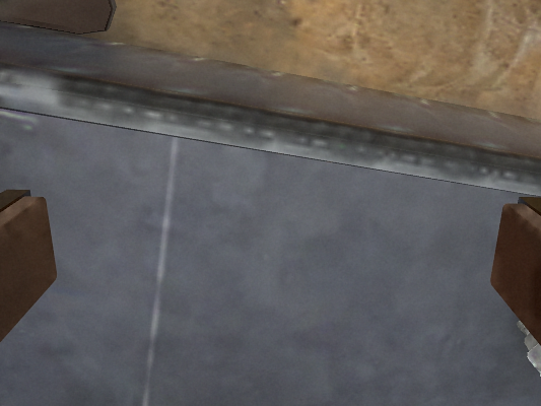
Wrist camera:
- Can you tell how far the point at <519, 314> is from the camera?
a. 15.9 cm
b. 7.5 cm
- b
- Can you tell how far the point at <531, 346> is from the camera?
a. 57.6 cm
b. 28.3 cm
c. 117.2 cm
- b
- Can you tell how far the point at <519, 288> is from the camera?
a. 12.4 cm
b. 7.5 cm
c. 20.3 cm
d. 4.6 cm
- b
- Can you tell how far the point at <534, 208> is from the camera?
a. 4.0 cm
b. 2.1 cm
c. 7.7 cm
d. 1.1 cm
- c
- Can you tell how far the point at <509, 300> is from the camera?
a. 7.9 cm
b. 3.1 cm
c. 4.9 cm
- a
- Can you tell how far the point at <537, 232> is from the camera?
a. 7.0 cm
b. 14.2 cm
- a
